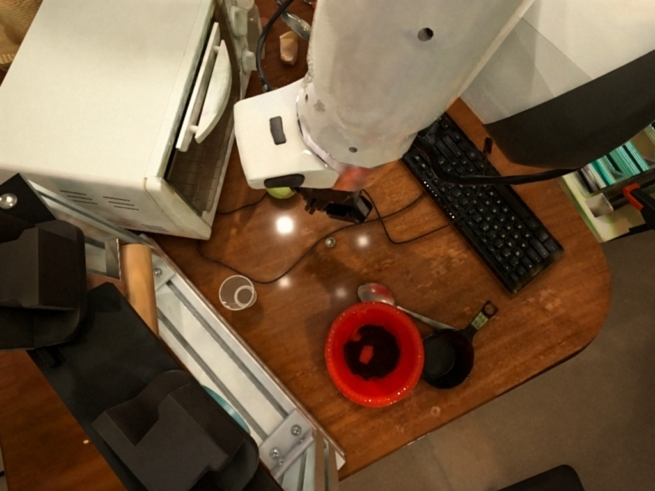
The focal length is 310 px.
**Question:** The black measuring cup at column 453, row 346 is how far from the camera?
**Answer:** 50.9 cm

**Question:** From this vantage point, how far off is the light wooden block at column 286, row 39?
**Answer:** 62.5 cm

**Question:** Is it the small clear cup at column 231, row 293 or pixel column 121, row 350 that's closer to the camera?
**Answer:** pixel column 121, row 350

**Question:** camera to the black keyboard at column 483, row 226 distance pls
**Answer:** 54.2 cm

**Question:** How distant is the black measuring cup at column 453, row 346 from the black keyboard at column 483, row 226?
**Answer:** 21.4 cm

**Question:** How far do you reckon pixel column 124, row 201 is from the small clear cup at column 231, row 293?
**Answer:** 20.5 cm

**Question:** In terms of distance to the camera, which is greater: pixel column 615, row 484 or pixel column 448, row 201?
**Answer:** pixel column 615, row 484

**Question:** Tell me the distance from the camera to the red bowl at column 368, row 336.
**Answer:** 50.5 cm

